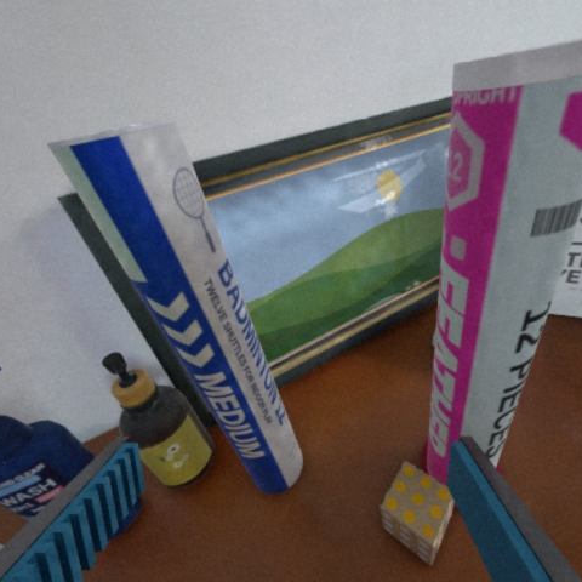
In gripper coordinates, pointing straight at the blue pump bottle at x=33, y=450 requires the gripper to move down.
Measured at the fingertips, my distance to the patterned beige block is 10.6 in.
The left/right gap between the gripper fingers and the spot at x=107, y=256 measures 9.0 in to the left.
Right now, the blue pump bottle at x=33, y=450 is 12.9 in from the gripper tips.
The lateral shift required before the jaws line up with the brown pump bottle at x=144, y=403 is 7.3 in to the left.
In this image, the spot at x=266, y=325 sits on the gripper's left.
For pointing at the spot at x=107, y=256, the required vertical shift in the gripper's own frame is up.
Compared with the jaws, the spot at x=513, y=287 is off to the right.
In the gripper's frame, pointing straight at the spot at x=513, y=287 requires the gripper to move up.
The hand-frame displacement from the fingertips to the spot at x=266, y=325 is 3.1 in to the left, 3.2 in down and 14.2 in forward.
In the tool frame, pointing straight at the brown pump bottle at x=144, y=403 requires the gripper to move down.
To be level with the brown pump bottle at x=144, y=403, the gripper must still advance 8.5 in.
